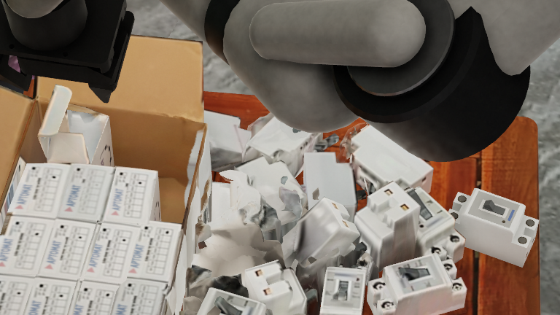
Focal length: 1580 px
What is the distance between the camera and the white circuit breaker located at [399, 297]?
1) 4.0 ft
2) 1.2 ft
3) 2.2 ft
1) 4.0 ft
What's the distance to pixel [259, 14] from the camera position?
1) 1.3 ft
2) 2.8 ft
2) 2.8 ft
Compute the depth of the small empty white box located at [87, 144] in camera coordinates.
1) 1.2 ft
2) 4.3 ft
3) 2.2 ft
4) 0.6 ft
2) 4.3 ft
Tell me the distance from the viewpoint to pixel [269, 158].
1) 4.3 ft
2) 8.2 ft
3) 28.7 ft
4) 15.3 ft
1) 4.3 ft
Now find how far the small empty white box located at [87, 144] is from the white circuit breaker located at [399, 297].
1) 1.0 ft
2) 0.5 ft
1) 1.0 ft
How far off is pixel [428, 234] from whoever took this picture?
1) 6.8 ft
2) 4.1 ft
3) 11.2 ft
2) 4.1 ft
